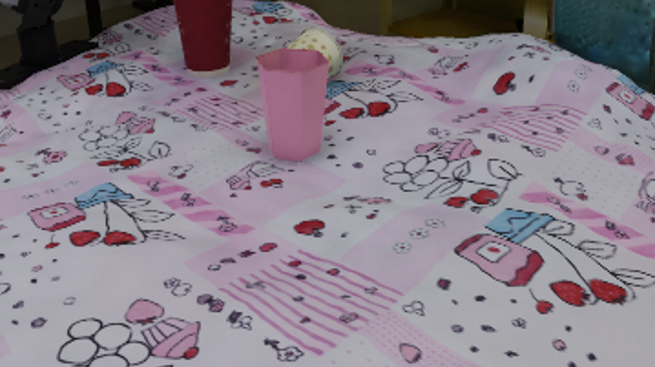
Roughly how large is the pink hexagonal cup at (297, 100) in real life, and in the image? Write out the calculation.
Real span: about 11.2 cm
Endpoints: (290, 47), (305, 158)
Span in the image = sqrt((305 - 290)^2 + (158 - 47)^2) = 112 px
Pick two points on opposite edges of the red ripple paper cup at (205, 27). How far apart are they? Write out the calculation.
Real span: about 7.1 cm
Endpoints: (179, 30), (231, 26)
Span in the image = sqrt((231 - 179)^2 + (30 - 26)^2) = 52 px
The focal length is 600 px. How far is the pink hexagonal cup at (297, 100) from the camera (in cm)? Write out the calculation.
Distance from the camera = focal length * real span / span in the image = 600 * 11.2 / 112 = 60.0 cm
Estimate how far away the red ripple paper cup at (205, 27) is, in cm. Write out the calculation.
Distance from the camera = focal length * real span / span in the image = 600 * 7.1 / 52 = 81.9 cm
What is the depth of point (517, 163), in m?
0.523
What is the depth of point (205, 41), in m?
0.783
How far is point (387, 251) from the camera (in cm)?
42.5
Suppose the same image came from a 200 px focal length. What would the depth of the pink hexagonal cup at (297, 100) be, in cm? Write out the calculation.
Distance from the camera = focal length * real span / span in the image = 200 * 11.2 / 112 = 20.0 cm
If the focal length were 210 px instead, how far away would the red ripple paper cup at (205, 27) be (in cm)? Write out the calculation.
Distance from the camera = focal length * real span / span in the image = 210 * 7.1 / 52 = 28.7 cm
